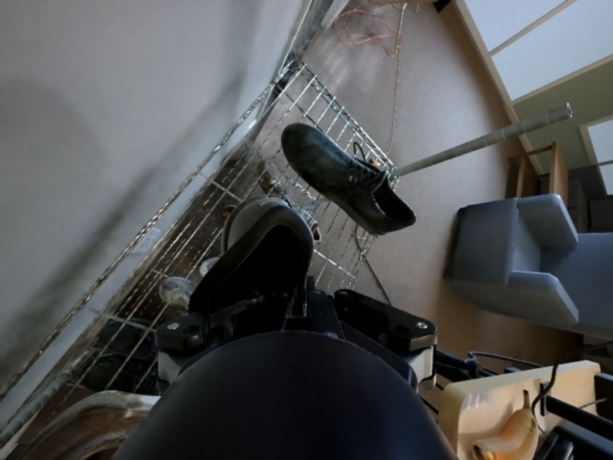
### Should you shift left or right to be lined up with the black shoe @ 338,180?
Right.

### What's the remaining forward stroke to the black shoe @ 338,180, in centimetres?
19.6cm.

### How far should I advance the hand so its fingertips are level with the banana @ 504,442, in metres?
0.055m.

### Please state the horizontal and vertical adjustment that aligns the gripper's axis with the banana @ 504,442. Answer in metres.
Right 0.262m and down 0.231m.

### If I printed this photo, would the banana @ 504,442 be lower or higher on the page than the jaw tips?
Lower.

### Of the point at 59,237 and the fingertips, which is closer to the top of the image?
The point at 59,237.

